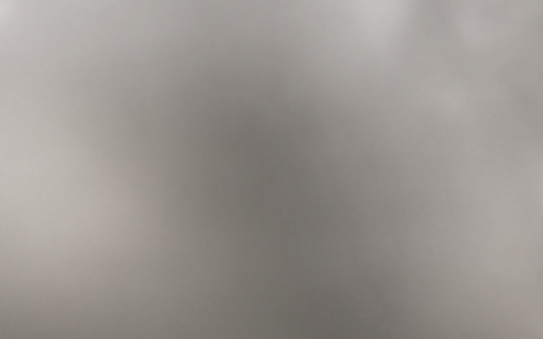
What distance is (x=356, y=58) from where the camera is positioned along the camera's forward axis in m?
0.981

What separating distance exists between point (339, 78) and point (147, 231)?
0.074 meters

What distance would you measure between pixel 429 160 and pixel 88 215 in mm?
103

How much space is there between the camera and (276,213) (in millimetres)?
978

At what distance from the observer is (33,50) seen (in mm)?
974

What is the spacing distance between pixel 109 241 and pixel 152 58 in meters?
0.057

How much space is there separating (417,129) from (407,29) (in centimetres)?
3.0

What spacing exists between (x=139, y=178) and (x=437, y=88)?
0.306 feet

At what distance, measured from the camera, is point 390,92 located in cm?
97.9

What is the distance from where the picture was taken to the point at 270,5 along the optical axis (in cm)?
98.3

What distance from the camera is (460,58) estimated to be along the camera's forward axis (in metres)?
0.975

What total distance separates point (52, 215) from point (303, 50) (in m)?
0.091

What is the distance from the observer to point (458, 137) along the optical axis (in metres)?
0.973

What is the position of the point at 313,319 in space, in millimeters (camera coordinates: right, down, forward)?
(12, 45, 969)

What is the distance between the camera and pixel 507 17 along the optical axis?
970mm

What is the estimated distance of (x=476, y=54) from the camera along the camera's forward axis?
3.193ft

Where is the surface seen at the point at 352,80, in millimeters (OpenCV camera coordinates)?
(24, -27, 981)

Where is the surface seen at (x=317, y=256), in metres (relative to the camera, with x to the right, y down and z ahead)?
(0.014, 0.026, 0.974)
